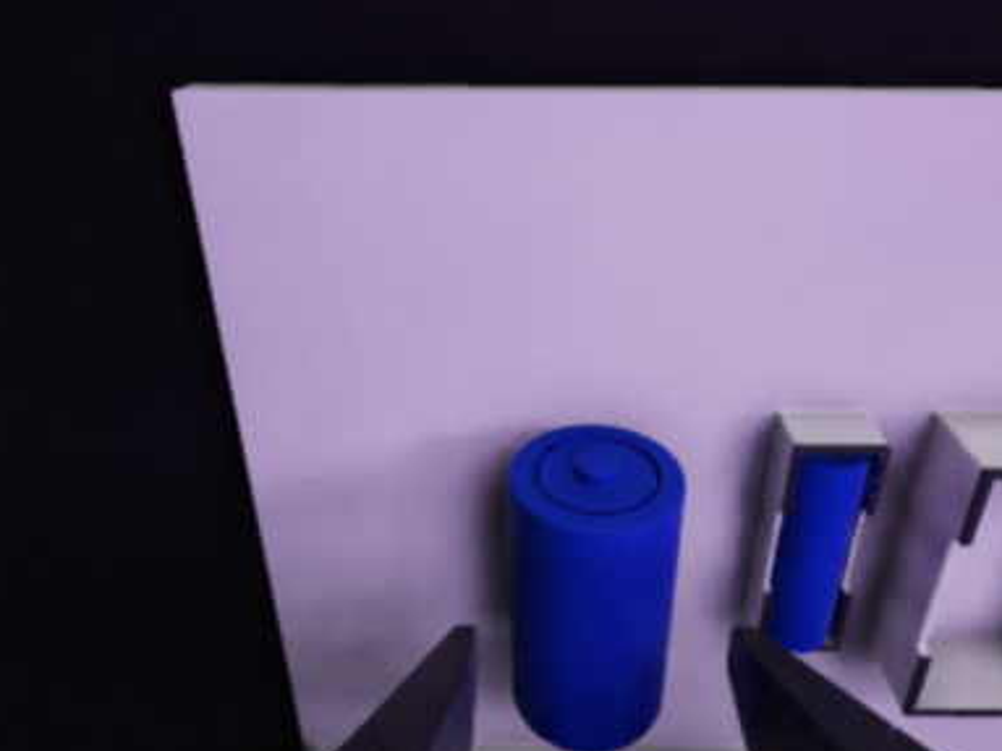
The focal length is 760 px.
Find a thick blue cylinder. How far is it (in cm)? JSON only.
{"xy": [608, 663], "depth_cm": 13.9}
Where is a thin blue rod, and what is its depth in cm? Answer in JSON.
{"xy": [804, 579], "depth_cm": 15.4}
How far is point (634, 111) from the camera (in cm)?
12.7
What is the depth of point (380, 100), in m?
0.126
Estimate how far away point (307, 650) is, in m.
0.185
